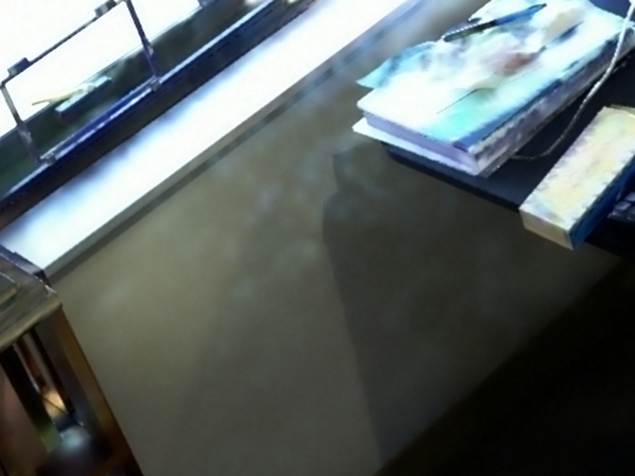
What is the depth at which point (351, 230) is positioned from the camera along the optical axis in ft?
8.662

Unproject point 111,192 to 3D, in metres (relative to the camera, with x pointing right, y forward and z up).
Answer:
(-0.264, 2.386, 0.058)

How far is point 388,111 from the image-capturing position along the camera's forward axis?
92.30 inches

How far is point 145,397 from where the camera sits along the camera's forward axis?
2498 mm

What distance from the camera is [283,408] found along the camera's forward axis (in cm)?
267.0

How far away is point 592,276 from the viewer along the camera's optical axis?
3.010m

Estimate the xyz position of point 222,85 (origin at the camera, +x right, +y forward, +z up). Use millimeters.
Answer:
(-127, 2508, 205)

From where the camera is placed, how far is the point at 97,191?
7.870 ft

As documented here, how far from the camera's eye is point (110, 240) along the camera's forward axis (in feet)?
7.793

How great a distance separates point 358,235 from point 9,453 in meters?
0.752

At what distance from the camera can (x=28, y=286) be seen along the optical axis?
6.172 feet

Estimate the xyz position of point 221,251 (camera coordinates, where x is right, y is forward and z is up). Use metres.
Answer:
(-0.128, 2.500, -0.018)

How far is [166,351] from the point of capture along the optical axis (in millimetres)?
2496
